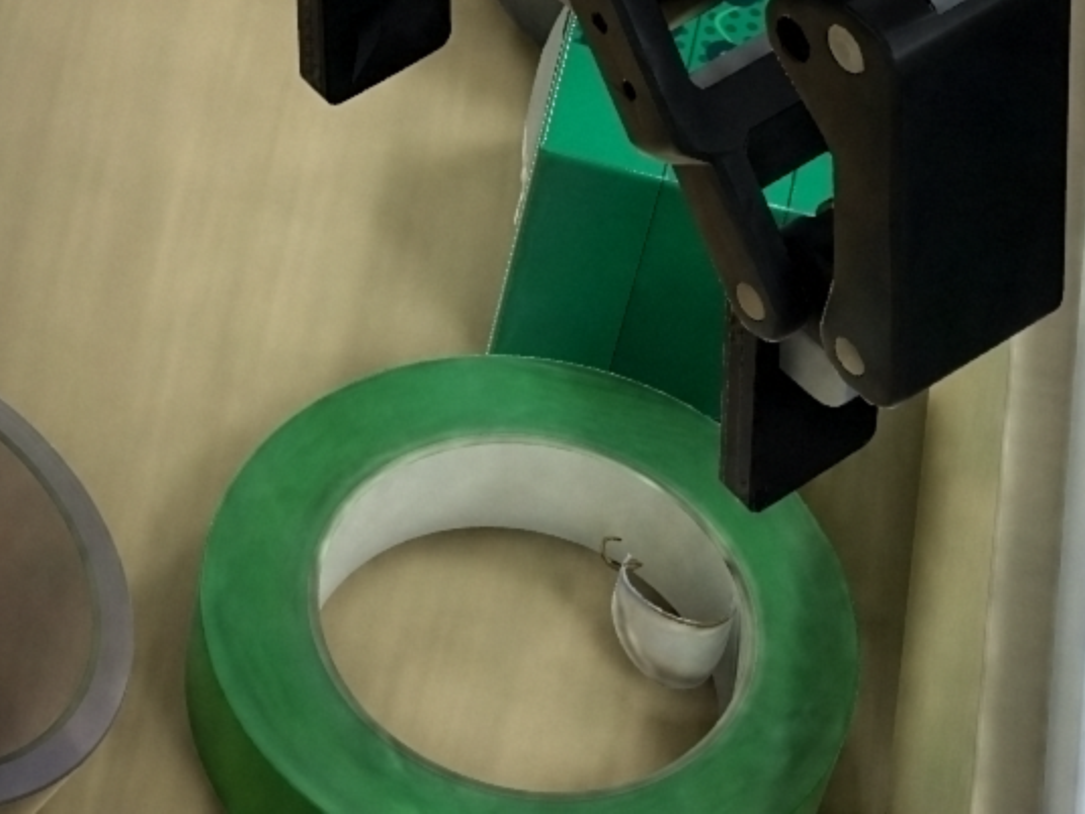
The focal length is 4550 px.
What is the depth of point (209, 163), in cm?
88.9
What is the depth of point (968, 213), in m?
0.518
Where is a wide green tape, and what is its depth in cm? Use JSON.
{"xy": [772, 687], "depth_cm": 80.1}
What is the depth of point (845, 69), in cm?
50.3
